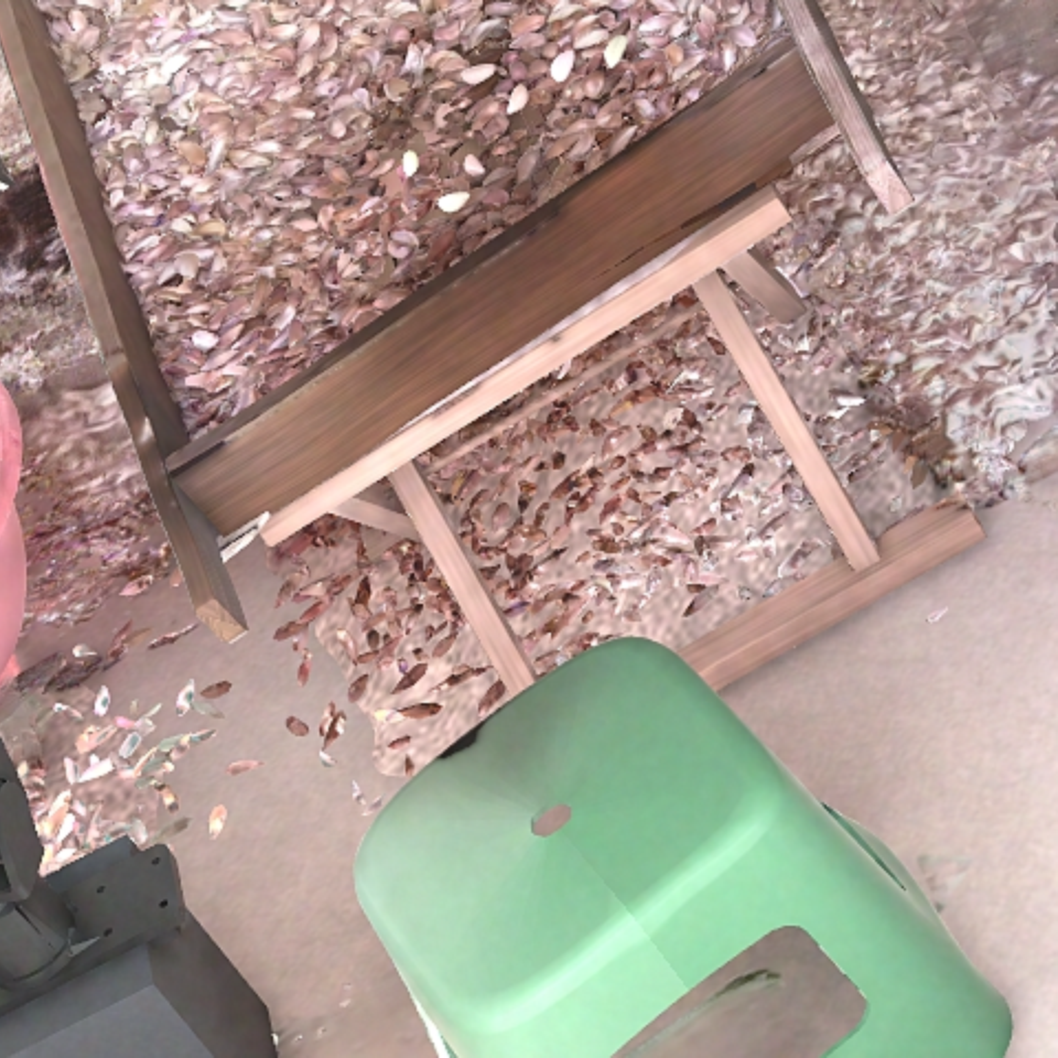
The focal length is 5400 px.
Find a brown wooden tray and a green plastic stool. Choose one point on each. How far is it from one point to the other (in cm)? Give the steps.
Brown wooden tray: pixel (653, 190), depth: about 331.0 cm
Green plastic stool: pixel (693, 825), depth: about 305.7 cm
Gap across the image: about 37.5 cm
Depth gap = 331.0 - 305.7 = 25.3 cm
Total distance = sqrt(gap across the image^2 + depth gap^2) = sqrt(37.5^2 + 25.3^2) = 45.2 cm
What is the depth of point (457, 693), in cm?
364.2
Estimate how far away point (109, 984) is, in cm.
333.6
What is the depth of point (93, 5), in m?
3.845
